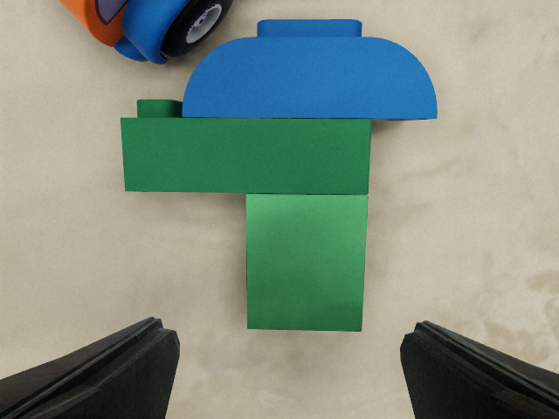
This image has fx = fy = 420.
Of the spot at (376, 180) and the spot at (161, 138), the more remote from the camera is the spot at (376, 180).
In camera coordinates, the spot at (224, 195) has a depth of 14.2 cm.
The distance between the lens and the spot at (480, 280) is 14.5 cm.
Going straight from the spot at (224, 195) to the spot at (224, 413) covers 8.4 cm.
Relative to the camera, the spot at (471, 221) sits at a depth of 14.1 cm.
The distance of the spot at (376, 180) from the spot at (57, 140) is about 10.8 cm.
